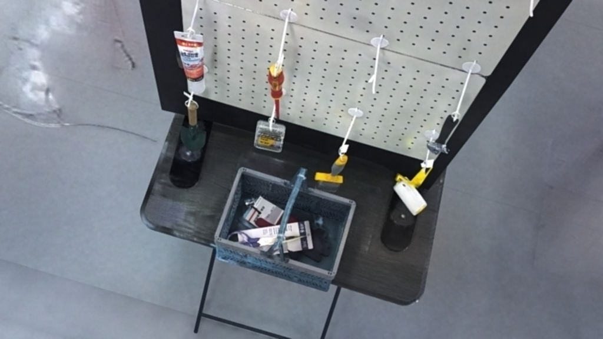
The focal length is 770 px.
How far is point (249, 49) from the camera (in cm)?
157.0
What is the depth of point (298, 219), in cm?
197.6
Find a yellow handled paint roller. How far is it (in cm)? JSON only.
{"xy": [413, 198], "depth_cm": 177.8}
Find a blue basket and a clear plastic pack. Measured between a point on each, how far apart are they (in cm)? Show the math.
Blue basket: pixel (284, 270), depth: about 187.4 cm
Clear plastic pack: pixel (277, 135), depth: about 172.2 cm
Offset in the image plane: about 32.2 cm
Depth offset = 187.4 - 172.2 = 15.2 cm
Straight-line distance = sqrt(offset in the image plane^2 + depth offset^2) = sqrt(32.2^2 + 15.2^2) = 35.6 cm
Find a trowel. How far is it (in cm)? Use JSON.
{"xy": [192, 143], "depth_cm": 184.2}
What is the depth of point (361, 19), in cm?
137.6
